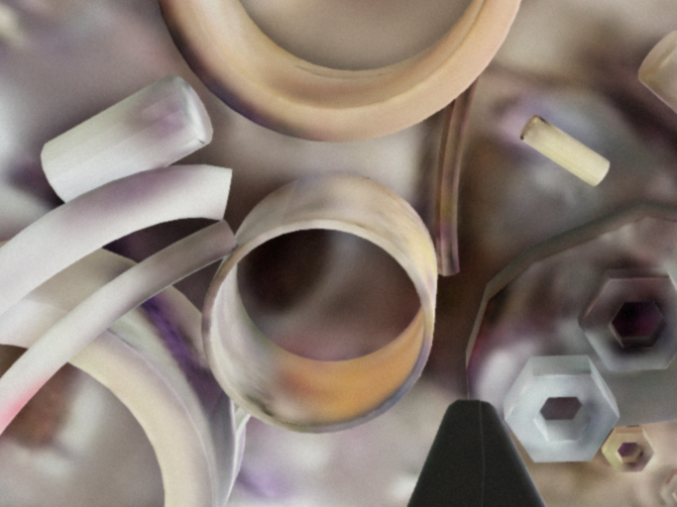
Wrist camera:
Say how far the short hollow cylinder @ (227, 343) is from point (142, 407). Measure in centimeters.
=> 1.4
What's the distance from my viewpoint to the short hollow cylinder @ (227, 343)? Measure in centimeters.
=> 17.0
how far between point (586, 447) and point (70, 333)
Measure in centimeters.
=> 7.0
Find the distance between point (285, 57) and the camera. Measure in centimeters.
=> 16.5
